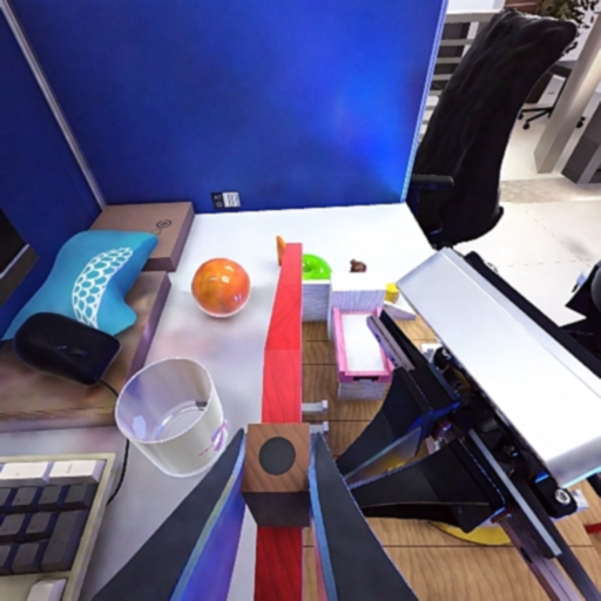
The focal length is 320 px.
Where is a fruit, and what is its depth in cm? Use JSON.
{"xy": [224, 295], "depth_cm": 40.5}
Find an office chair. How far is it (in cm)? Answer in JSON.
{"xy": [465, 152], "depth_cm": 104.7}
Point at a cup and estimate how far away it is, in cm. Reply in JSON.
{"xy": [171, 400], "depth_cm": 33.8}
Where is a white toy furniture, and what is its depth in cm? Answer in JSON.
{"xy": [345, 295], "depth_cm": 30.3}
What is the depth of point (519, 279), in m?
1.596
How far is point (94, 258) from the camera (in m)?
0.425
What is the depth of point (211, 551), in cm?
6.6
